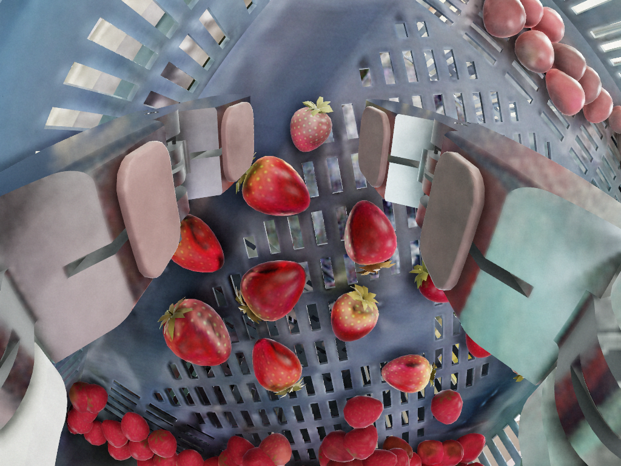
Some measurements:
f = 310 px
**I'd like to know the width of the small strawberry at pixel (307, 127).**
~2.2 centimeters

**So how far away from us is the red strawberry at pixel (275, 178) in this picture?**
~14.8 centimeters

